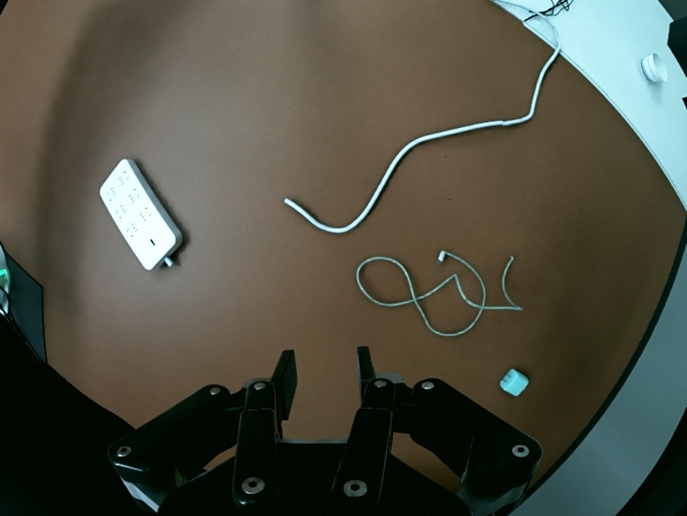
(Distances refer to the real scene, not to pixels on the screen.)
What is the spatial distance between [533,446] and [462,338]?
0.460 metres

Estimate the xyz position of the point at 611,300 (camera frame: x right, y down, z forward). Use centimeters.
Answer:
(60.8, 9.6, 48.3)

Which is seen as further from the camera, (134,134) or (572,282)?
(572,282)

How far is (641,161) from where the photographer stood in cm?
41.8

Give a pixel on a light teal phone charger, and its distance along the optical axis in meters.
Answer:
(516, 380), 0.478 meters

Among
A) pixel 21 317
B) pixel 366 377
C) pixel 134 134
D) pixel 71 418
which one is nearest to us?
pixel 366 377

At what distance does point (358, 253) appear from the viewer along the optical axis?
455mm

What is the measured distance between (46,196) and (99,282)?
25.3 centimetres

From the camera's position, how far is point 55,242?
44.1cm

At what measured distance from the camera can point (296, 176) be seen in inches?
16.93

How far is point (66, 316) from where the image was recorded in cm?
47.6

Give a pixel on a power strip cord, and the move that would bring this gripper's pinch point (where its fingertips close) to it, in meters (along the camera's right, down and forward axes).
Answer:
[437, 135], offset (0.150, -0.241, 0.247)

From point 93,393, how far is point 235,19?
888 mm

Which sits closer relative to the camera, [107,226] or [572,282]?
[107,226]

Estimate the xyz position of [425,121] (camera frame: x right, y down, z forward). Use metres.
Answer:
(0.125, -0.209, 0.414)

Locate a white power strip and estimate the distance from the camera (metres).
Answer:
(147, 227), 0.414 metres

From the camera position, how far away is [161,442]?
0.235 feet

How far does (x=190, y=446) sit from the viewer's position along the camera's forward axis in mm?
86

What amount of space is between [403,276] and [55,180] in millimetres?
737

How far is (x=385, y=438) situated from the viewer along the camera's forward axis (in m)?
0.076

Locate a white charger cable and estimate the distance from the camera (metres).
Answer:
(443, 253), 0.443 metres
